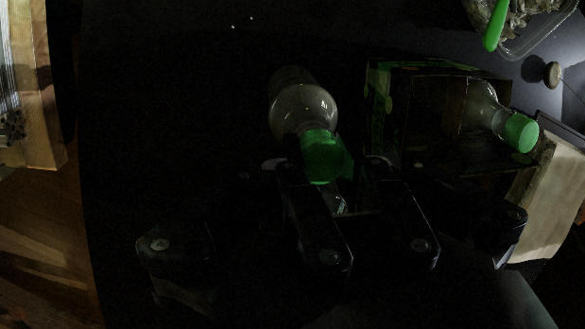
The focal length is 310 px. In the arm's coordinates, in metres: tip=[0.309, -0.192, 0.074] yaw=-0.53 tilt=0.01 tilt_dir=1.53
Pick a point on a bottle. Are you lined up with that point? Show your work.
Bottle: pixel (297, 99)
Going straight down, the gripper lands at: (311, 138)
Error right in the picture ≈ -0.007 m
Error up in the picture ≈ 0.018 m
Picture right, in the arm's axes = (cos(yaw), sin(yaw)) = (cos(-0.53), sin(-0.53)) = (0.863, -0.506)
Picture up, in the arm's axes = (-sin(yaw), cos(yaw)) = (0.506, 0.863)
Move = error right * picture right + error up * picture up = -0.007 * (0.863, -0.506) + 0.018 * (0.506, 0.863) = (0.003, 0.019) m
Goal = tip + move = (0.309, -0.192) + (0.003, 0.019) = (0.312, -0.173) m
Length of the move = sqrt(0.003^2 + 0.019^2) = 0.019 m
Lined up (within 0.02 m)? 0.019 < 0.02, so yes
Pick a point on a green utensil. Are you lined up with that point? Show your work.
Green utensil: pixel (501, 5)
Going straight down, the gripper lands at: (311, 138)
Error right in the picture ≈ 0.205 m
Error up in the picture ≈ 0.098 m
Picture right, in the arm's axes = (cos(yaw), sin(yaw)) = (cos(-0.53), sin(-0.53)) = (0.863, -0.506)
Picture up, in the arm's axes = (-sin(yaw), cos(yaw)) = (0.506, 0.863)
Move = error right * picture right + error up * picture up = 0.205 * (0.863, -0.506) + 0.098 * (0.506, 0.863) = (0.227, -0.019) m
Goal = tip + move = (0.309, -0.192) + (0.227, -0.019) = (0.536, -0.211) m
Length of the move = sqrt(0.227^2 + (-0.019)^2) = 0.228 m
Lined up (within 0.02 m)? 0.228 >= 0.02, so no
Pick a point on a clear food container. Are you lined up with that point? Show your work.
Clear food container: pixel (532, 30)
Going straight down, the gripper lands at: (311, 138)
Error right in the picture ≈ 0.278 m
Error up in the picture ≈ 0.078 m
Picture right, in the arm's axes = (cos(yaw), sin(yaw)) = (cos(-0.53), sin(-0.53)) = (0.863, -0.506)
Picture up, in the arm's axes = (-sin(yaw), cos(yaw)) = (0.506, 0.863)
Move = error right * picture right + error up * picture up = 0.278 * (0.863, -0.506) + 0.078 * (0.506, 0.863) = (0.279, -0.073) m
Goal = tip + move = (0.309, -0.192) + (0.279, -0.073) = (0.588, -0.265) m
Length of the move = sqrt(0.279^2 + (-0.073)^2) = 0.288 m
Lined up (within 0.02 m)? 0.288 >= 0.02, so no
